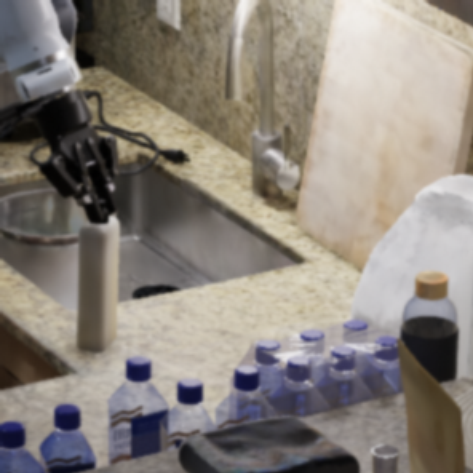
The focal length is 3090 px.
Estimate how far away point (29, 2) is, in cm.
409.4
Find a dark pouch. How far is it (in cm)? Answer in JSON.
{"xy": [301, 472], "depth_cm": 351.7}
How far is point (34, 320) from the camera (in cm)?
429.6
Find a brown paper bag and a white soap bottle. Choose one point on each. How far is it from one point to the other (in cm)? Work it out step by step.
Brown paper bag: at (438, 457), depth ≈ 344.3 cm
White soap bottle: at (106, 253), depth ≈ 415.2 cm
Gap in the image plane ≈ 49.6 cm
Depth gap = 415.2 - 344.3 = 70.9 cm
Straight-line distance = √(gap in the image plane² + depth gap²) = √(49.6² + 70.9²) = 86.5 cm
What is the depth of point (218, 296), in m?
4.398
